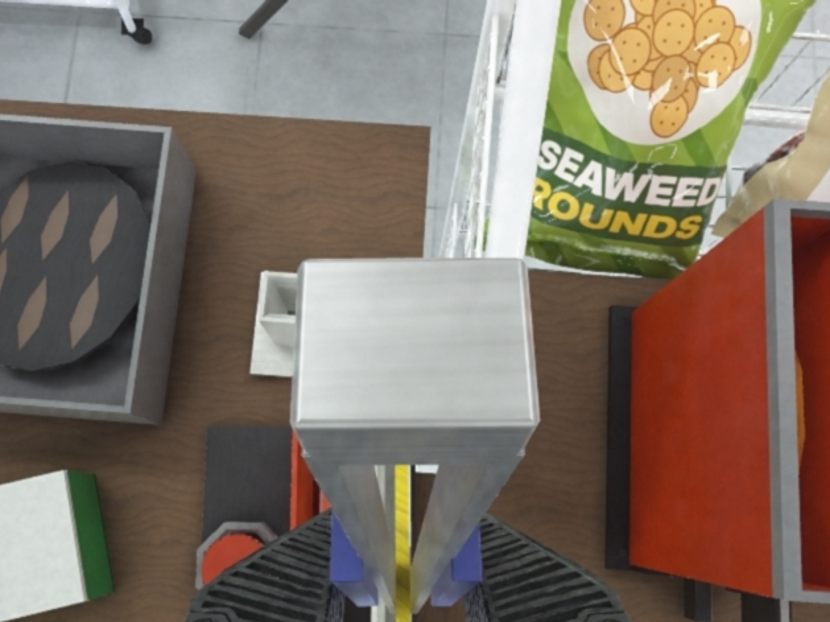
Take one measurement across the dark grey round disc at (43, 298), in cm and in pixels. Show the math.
Real size ≈ 14.7 cm
Opposite edges: (33, 372), (64, 162)
Size in pixels = √((64 − 33)² + (372 − 162)²) = 212 px
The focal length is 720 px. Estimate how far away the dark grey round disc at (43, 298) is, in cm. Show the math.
Depth = focal length × real size / size in pixels = 720 × 14.7 / 212 = 49.9 cm
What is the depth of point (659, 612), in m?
0.452
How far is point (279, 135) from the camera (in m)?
0.508
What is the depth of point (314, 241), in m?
0.494
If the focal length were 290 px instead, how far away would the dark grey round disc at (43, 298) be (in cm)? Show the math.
Depth = focal length × real size / size in pixels = 290 × 14.7 / 212 = 20.1 cm
